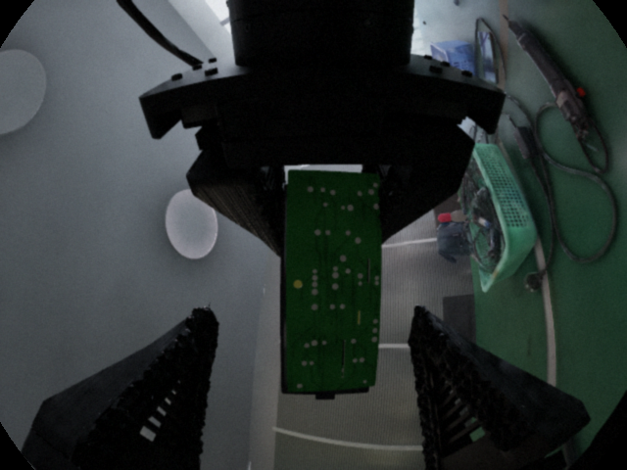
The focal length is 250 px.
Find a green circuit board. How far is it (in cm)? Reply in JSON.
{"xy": [331, 247], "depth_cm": 9.1}
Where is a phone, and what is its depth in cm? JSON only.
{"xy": [489, 42], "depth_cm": 37.5}
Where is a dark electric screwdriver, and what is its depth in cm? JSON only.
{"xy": [561, 95], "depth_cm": 18.6}
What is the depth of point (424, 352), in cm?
8.3
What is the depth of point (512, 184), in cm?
48.9
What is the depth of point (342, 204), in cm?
9.3
